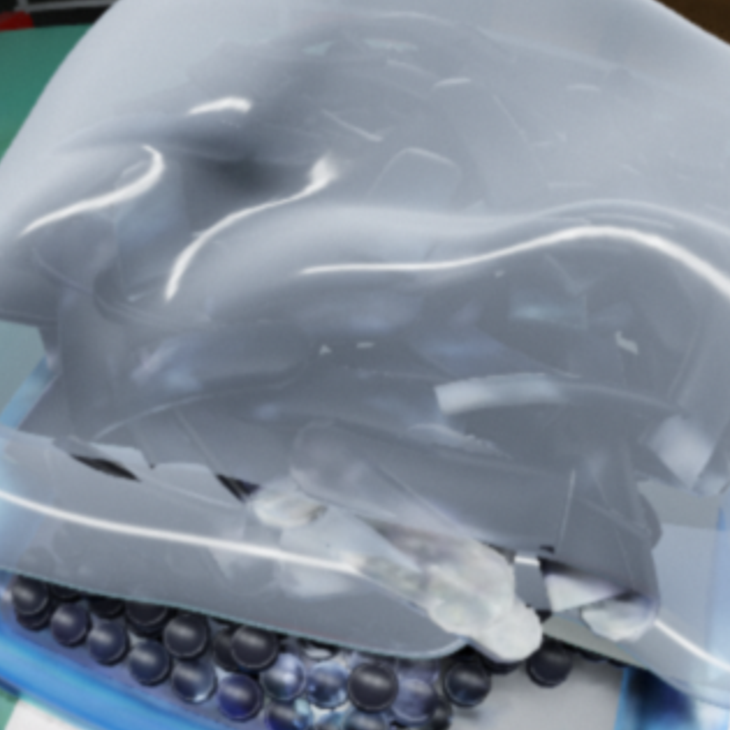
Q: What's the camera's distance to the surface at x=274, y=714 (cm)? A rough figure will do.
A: 18
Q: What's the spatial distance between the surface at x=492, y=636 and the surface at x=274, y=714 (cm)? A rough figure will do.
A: 8
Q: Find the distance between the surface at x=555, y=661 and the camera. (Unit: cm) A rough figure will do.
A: 20
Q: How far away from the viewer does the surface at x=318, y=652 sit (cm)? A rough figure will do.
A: 20
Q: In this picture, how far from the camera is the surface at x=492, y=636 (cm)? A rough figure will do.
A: 16
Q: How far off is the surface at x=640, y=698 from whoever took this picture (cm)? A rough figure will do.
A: 19
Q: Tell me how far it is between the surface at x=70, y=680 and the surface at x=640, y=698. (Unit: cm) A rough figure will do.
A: 20
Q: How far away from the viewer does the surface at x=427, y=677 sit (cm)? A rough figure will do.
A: 19
